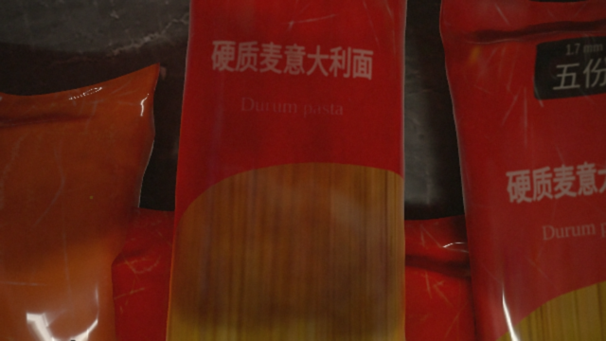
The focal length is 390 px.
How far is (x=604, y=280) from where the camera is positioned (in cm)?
13.2

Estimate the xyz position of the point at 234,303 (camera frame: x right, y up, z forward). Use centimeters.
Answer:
(-2.1, -4.0, 11.8)

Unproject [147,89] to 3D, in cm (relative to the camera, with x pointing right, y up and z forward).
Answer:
(-5.9, 3.1, 14.8)

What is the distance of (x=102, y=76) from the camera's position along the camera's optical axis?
0.182m

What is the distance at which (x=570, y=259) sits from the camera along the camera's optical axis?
5.15 inches

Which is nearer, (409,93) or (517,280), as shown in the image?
(517,280)

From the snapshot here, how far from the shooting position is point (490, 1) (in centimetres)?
13.2

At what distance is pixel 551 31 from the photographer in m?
0.136

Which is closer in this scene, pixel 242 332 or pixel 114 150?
pixel 242 332

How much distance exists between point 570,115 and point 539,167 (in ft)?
0.065

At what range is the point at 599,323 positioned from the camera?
0.132 m

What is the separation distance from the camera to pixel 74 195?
144mm

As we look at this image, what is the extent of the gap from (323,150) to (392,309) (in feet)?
0.182

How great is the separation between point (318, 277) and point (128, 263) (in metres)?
0.077

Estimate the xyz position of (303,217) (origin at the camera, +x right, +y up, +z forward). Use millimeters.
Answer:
(0, -15, 124)

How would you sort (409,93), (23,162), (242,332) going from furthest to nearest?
1. (409,93)
2. (23,162)
3. (242,332)

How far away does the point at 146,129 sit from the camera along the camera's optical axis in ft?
0.505

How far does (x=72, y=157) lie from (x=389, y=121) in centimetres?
11.5

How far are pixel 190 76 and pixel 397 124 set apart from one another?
0.073 m

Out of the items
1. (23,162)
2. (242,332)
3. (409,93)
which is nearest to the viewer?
(242,332)

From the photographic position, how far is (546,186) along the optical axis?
12.9 cm
